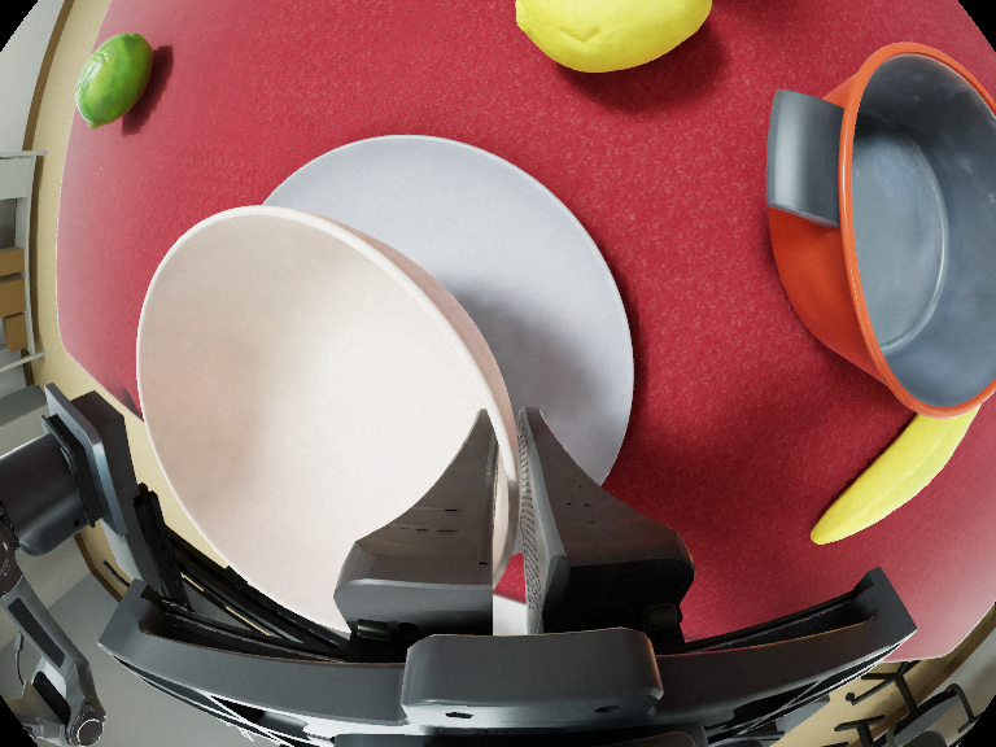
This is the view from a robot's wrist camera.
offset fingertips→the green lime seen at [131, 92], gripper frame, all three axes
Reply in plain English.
It's 28.0 cm left, 18.4 cm up and 14.5 cm forward.

